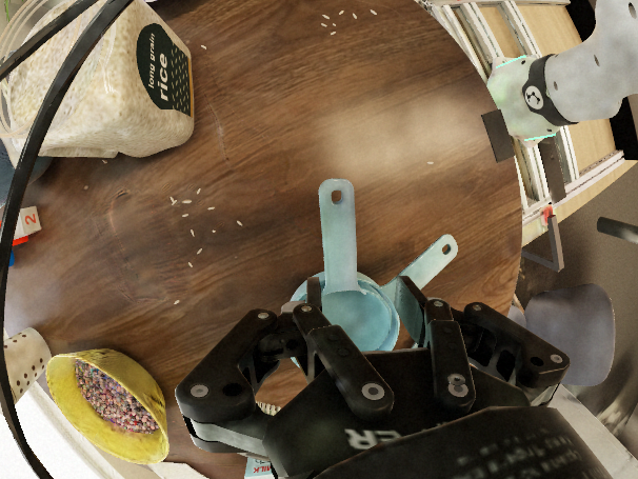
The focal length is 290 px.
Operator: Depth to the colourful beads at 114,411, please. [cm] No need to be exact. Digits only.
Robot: 25
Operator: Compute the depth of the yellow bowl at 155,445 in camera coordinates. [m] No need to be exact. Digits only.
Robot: 0.25
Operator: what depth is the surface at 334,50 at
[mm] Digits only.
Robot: 214
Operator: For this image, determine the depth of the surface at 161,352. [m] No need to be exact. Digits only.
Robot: 0.27
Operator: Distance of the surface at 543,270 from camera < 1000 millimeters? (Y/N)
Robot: N.
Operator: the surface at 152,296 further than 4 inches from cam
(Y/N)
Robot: Y.
